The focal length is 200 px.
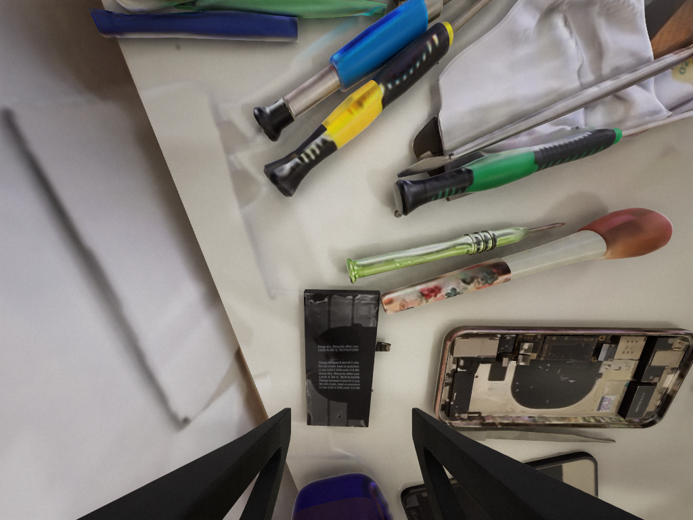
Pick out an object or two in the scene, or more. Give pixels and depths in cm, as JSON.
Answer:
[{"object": "phone housing", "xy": [574, 393], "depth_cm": 13.5}, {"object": "black phone battery", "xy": [327, 312], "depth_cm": 11.8}, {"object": "floral handle brush", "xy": [633, 237], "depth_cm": 8.9}]

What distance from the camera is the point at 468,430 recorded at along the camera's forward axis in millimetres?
143

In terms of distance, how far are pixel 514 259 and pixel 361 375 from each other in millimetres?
108

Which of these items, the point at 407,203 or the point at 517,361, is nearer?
the point at 407,203

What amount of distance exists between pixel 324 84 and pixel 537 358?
189mm

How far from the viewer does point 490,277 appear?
0.101m

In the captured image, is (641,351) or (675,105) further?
(641,351)

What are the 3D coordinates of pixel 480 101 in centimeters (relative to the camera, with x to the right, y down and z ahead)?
(6.0, -7.1, 9.1)

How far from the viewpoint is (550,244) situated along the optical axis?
0.101 meters

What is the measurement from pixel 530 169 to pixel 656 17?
0.080m

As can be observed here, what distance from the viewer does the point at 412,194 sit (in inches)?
3.53

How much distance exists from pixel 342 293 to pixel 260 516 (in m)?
0.085

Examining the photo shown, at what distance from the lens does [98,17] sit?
0.085m

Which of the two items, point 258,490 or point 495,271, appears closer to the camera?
point 258,490

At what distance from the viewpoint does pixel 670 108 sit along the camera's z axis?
3.62 inches

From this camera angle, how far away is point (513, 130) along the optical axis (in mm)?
89

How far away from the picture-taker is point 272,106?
0.086 metres

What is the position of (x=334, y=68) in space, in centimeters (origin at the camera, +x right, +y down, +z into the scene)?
(-0.5, -7.8, 8.3)
